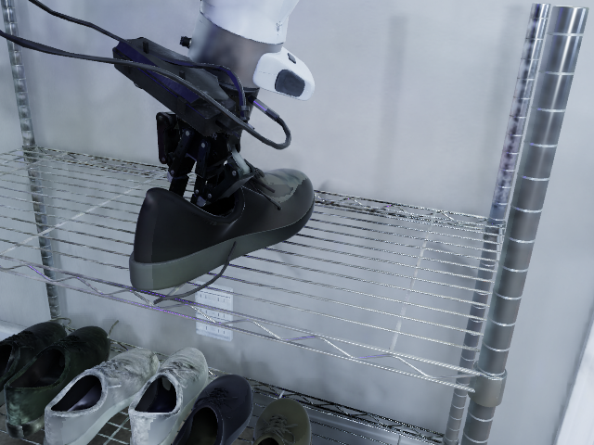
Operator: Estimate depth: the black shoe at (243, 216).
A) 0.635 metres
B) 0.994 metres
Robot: A
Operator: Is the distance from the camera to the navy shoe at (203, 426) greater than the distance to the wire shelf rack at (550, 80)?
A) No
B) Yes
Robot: B
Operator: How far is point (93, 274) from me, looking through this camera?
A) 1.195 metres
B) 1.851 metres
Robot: A
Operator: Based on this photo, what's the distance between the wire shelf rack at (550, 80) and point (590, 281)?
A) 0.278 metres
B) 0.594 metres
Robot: B
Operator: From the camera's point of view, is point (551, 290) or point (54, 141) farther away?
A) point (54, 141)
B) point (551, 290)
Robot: A
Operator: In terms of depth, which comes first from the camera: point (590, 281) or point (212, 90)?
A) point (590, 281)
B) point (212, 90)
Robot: B
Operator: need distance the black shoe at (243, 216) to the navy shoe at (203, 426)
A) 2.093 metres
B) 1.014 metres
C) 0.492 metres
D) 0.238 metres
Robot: C
